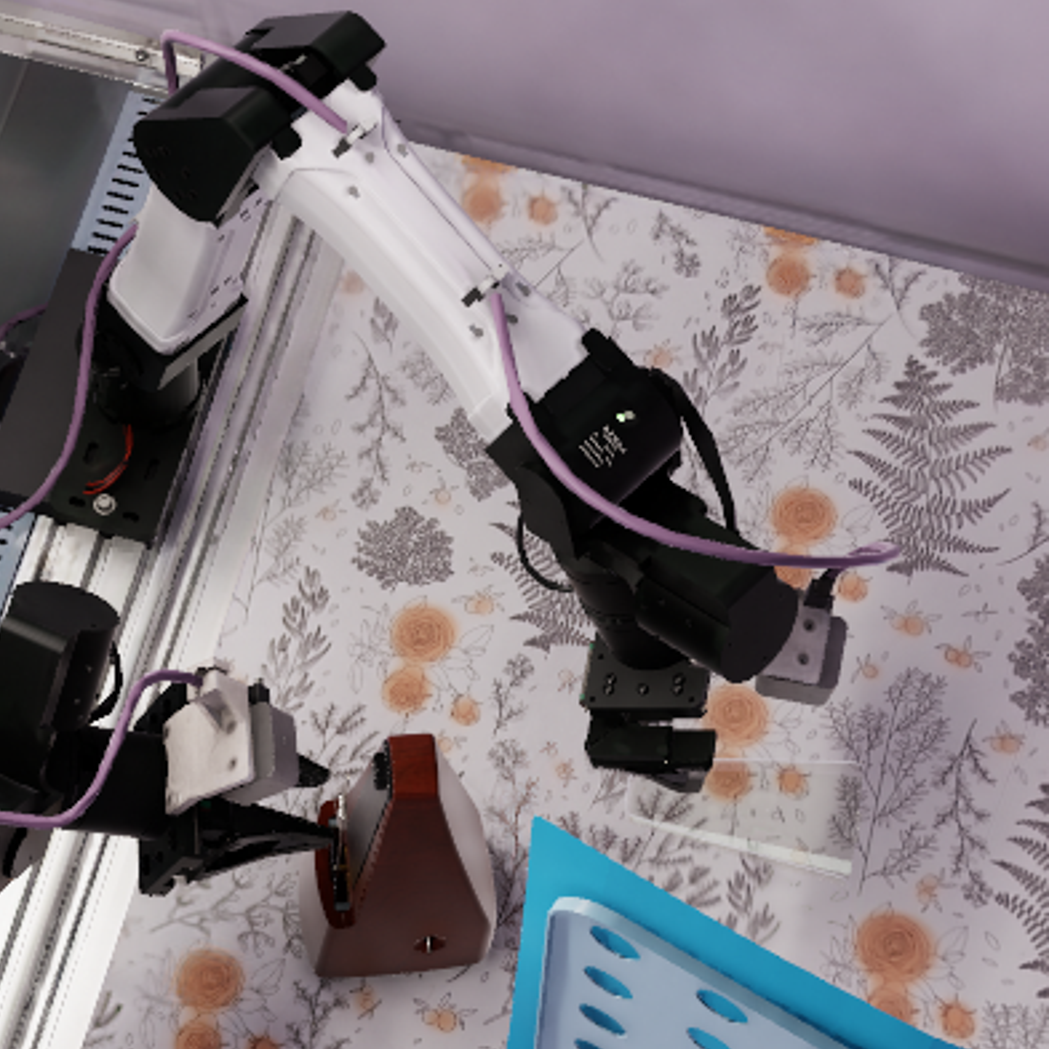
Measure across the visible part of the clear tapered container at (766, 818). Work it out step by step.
Actual size ≈ 13.9 cm
Edge pixels: (624, 810), (861, 824)
Apparent size = √((861 - 624)² + (824 - 810)²) = 237 px
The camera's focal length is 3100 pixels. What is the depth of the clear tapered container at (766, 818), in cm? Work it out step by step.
Distance from the camera = focal length · actual size / apparent size = 3100 · 13.9 / 237 = 181.8 cm
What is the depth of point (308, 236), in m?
2.04
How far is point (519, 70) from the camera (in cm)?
199.1
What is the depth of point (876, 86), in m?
1.90
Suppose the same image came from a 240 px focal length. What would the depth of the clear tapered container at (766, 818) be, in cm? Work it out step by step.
Distance from the camera = focal length · actual size / apparent size = 240 · 13.9 / 237 = 14.1 cm
